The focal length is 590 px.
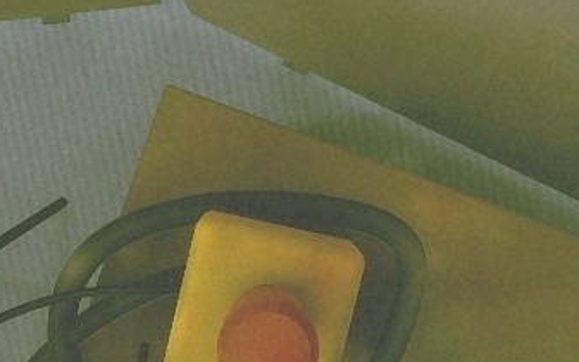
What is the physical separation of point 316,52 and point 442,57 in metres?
0.23

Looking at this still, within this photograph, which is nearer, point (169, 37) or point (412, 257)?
point (412, 257)

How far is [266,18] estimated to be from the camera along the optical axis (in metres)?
0.65

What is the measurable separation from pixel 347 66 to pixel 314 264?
487mm

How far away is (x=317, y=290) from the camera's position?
248mm

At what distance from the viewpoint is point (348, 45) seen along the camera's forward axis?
599mm

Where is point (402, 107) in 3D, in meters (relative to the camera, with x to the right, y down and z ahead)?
(0.147, -0.096, 0.798)

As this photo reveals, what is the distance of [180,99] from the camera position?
1.005ft

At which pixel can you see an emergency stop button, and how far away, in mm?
(235, 293), 246 mm

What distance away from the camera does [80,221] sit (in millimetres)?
880

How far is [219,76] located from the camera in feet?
2.88

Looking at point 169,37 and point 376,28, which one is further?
point 169,37

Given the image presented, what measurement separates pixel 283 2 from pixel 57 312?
0.36 m

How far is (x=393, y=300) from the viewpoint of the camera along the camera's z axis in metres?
0.31

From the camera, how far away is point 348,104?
88.8cm

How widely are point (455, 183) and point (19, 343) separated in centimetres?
71.3

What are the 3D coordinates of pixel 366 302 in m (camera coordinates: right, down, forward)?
(0.040, 0.065, 0.316)
